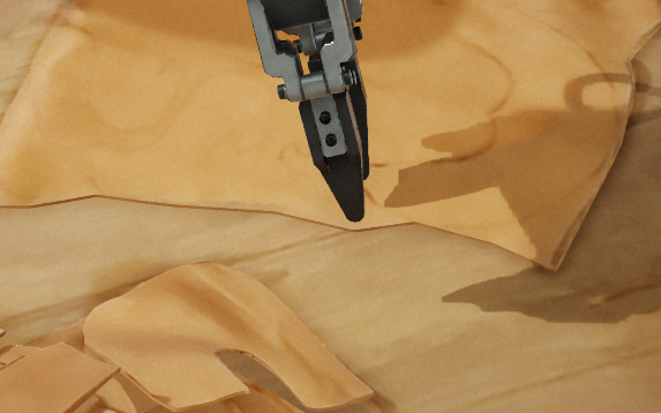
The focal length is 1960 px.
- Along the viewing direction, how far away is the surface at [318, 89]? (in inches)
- 31.1 inches.
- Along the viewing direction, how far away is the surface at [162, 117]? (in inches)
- 36.2 inches.
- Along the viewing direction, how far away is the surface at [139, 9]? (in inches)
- 37.8 inches.
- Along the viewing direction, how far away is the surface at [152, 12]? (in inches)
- 37.8 inches.
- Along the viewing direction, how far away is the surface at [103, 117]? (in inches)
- 36.2 inches.
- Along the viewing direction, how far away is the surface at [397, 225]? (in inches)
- 34.8 inches.
